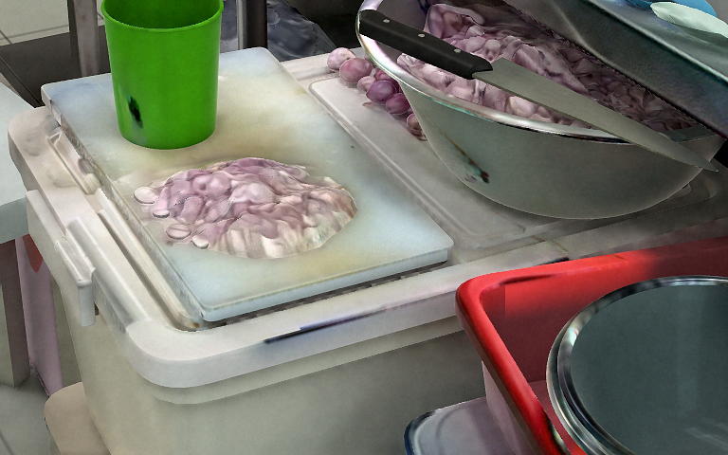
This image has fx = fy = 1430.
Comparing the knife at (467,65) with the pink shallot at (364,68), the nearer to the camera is the knife.
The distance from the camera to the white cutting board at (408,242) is 1.081 meters.
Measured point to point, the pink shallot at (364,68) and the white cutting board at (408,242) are 0.283 meters apart.
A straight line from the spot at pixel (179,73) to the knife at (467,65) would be 0.240 meters long.
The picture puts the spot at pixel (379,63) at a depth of 1.084 meters.
